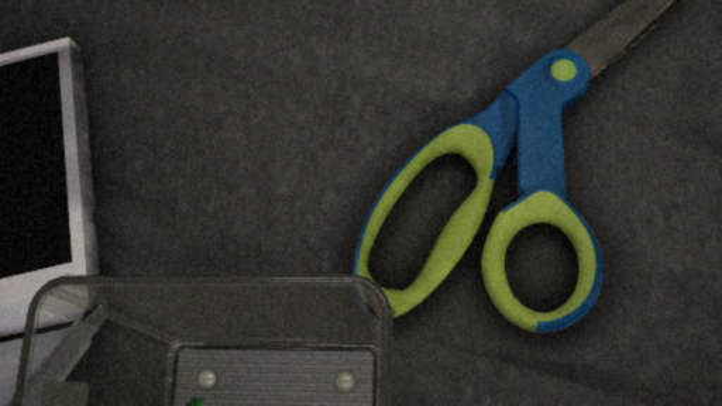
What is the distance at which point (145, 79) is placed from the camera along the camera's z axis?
0.301 meters

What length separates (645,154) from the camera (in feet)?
0.853

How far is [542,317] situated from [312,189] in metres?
0.100

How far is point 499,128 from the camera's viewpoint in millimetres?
260

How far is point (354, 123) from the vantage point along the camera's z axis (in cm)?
28.2

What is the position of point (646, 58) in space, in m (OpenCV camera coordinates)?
(0.110, -0.056, 0.270)

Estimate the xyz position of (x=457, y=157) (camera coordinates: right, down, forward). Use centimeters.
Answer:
(3.7, -1.8, 27.0)

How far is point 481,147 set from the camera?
258 millimetres

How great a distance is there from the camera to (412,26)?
0.288m

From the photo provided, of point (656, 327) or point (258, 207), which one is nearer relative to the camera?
point (656, 327)

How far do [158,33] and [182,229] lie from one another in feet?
0.291

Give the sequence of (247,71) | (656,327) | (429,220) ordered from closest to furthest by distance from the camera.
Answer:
(656,327), (429,220), (247,71)

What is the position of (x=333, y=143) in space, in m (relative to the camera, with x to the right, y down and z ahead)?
(-0.011, -0.024, 0.281)

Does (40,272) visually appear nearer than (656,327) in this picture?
No

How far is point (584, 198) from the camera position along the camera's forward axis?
0.849 feet

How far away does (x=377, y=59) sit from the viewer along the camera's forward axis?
11.29 inches

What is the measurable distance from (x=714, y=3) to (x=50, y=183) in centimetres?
27.1

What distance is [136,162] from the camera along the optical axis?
29.1 centimetres

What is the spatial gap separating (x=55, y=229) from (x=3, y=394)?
7.0cm

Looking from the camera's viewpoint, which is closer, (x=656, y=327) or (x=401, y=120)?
(x=656, y=327)

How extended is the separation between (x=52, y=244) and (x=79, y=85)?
71mm

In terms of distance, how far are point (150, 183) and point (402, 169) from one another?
106mm

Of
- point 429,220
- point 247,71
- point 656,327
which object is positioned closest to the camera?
point 656,327
